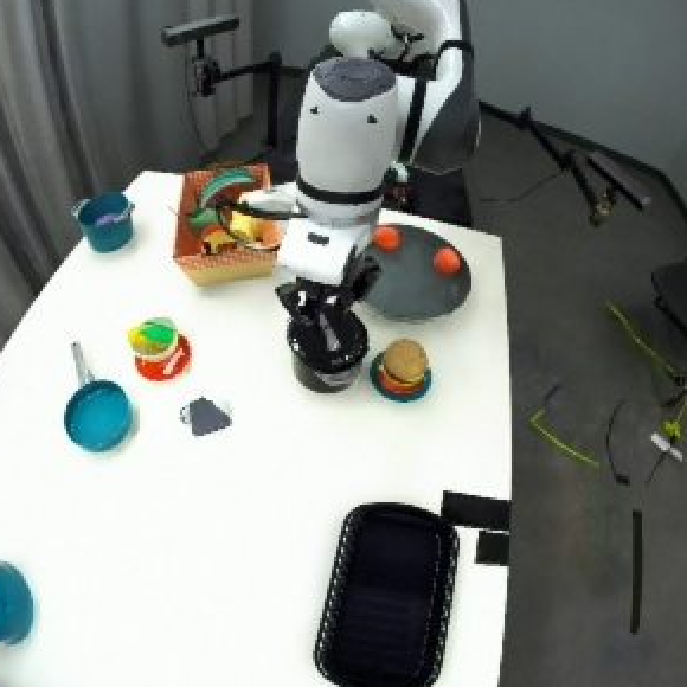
(1) I'd like to know how much farther the surface at (148, 238) is than the black pot @ (306, 375) from where the camera is.
Solution: The surface at (148, 238) is farther by 20.7 centimeters.
(2) The teal toy kettle @ (10, 595) vs the surface at (84, 167): is the first one farther from the camera? (Y/N)
Solution: N
(3) Depth to the black baking tray @ (363, 640), please.
Solution: 43.2 centimeters from the camera.
(4) Camera-to-surface at (271, 560) range?
Solution: Looks like 48.8 centimeters.
(5) How far is the surface at (415, 39) from me, looking through this camera?
Solution: Roughly 73.8 centimeters from the viewpoint.
(6) Estimate the camera's range to the surface at (273, 69).
Solution: Roughly 92.8 centimeters.
(7) Given the surface at (579, 375) and the surface at (384, 666), return the one farther from the camera.
Solution: The surface at (579, 375) sits farther back.
(8) how far between the black pot @ (306, 375) and the black baking tray @ (363, 640)
Solution: Around 36.8 centimeters, point to point.
